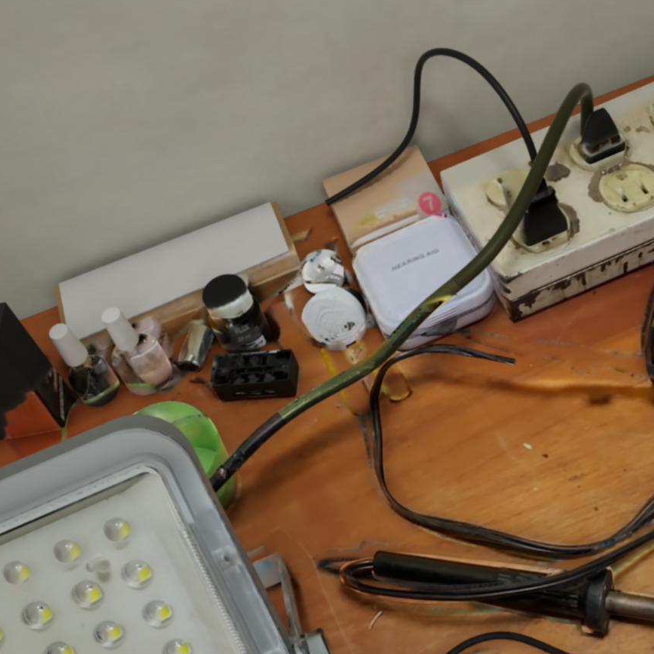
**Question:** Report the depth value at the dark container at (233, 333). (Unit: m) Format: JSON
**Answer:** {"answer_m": 0.643}

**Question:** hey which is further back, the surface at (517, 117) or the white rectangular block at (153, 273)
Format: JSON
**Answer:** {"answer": "white rectangular block at (153, 273)"}

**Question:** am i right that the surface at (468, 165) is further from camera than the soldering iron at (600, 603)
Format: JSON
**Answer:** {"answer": true}

